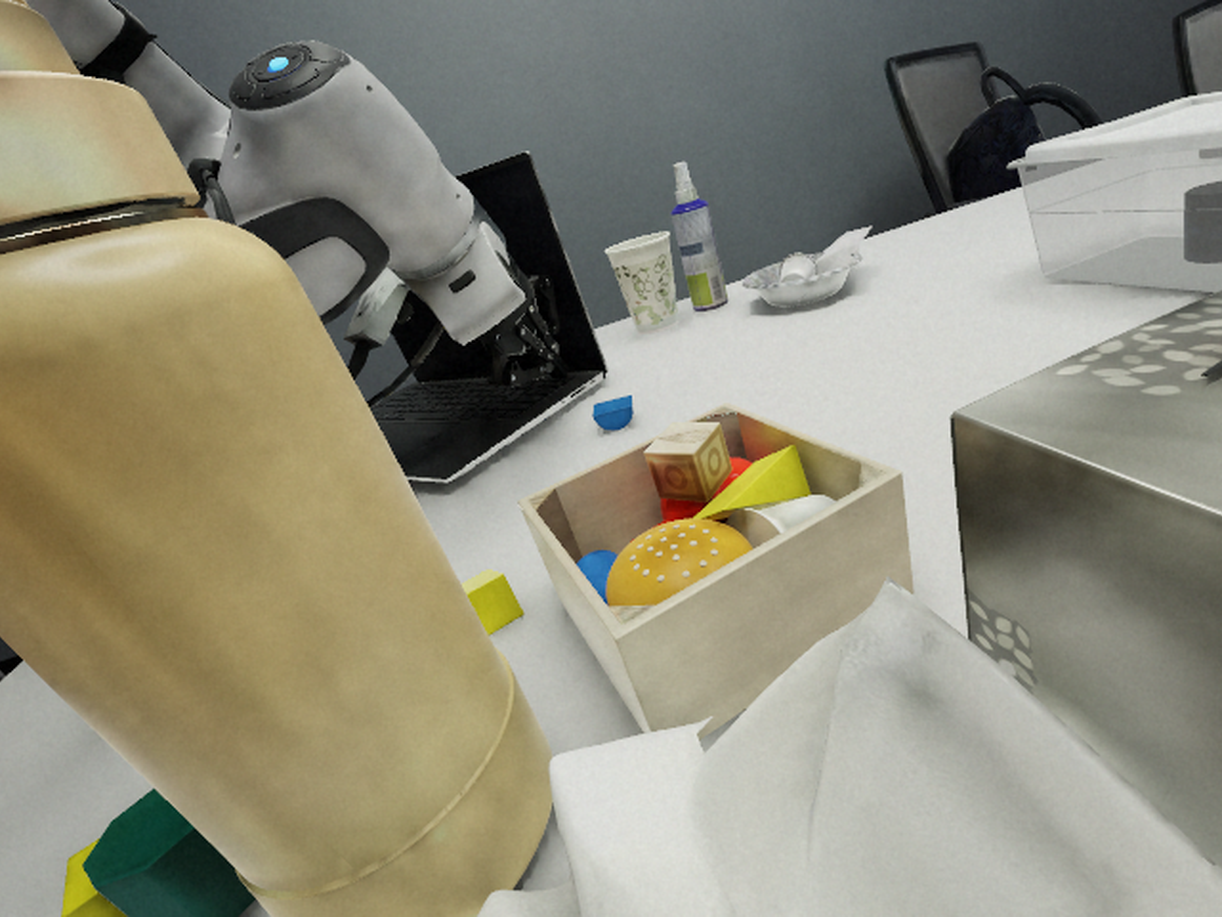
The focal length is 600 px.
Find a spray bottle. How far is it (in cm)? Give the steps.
Pixel: (697, 270)
Opposite edges: (688, 202), (710, 309)
Span in the image = √((710 − 688)² + (309 − 202)²) = 109 px
True span ≈ 14.0 cm
Distance from the camera = focal length × true span ÷ span in the image = 600 × 14.0 ÷ 109 = 77.1 cm
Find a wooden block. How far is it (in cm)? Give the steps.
Pixel: (682, 474)
Opposite edges: (677, 422), (699, 502)
Span in the image = √((699 − 677)² + (502 − 422)²) = 83 px
True span ≈ 4.3 cm
Distance from the camera = focal length × true span ÷ span in the image = 600 × 4.3 ÷ 83 = 31.1 cm
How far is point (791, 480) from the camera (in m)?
0.28
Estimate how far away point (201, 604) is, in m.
0.12
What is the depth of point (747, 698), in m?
0.23
